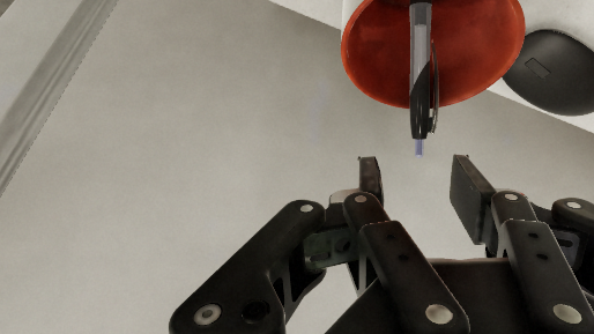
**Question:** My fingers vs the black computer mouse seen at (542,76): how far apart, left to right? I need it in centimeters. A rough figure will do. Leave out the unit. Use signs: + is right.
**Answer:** +12

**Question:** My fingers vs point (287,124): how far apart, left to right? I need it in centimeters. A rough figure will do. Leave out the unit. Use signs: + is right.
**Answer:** -8

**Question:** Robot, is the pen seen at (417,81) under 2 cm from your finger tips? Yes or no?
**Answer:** no

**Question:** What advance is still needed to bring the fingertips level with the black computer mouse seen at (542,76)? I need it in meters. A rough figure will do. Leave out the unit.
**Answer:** 0.12

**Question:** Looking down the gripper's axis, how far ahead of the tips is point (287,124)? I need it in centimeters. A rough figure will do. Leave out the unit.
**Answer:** 13

